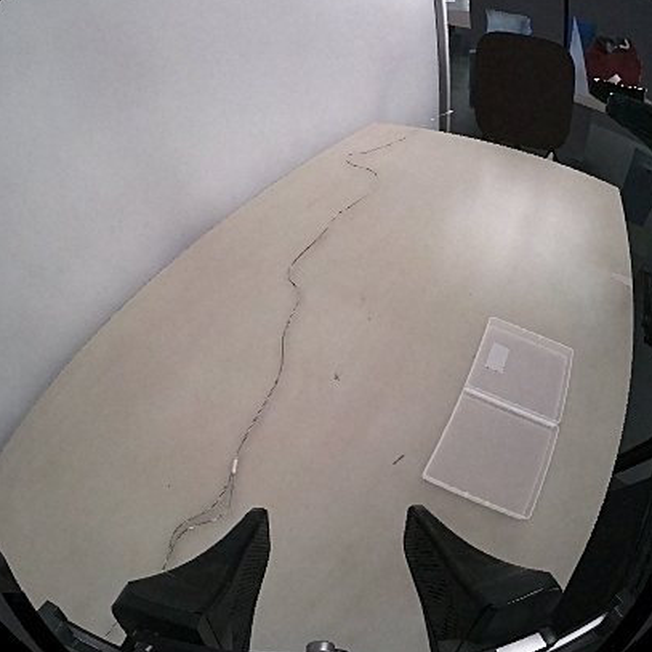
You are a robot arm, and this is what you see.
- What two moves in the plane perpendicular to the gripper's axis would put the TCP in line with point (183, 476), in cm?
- Left: 15.4 cm, then down: 8.8 cm.
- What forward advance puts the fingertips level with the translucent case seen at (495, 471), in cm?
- 11.8 cm.
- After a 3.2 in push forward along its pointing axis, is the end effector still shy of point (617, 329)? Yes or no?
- Yes.
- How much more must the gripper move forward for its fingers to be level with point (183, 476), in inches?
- 6.3 in.
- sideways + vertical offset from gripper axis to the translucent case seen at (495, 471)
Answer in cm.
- Right: 14.6 cm, then down: 5.9 cm.
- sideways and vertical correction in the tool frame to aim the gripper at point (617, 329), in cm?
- Right: 36.8 cm, then up: 6.0 cm.
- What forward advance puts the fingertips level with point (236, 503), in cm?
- 13.9 cm.
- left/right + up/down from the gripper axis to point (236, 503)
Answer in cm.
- Left: 9.0 cm, then down: 9.8 cm.
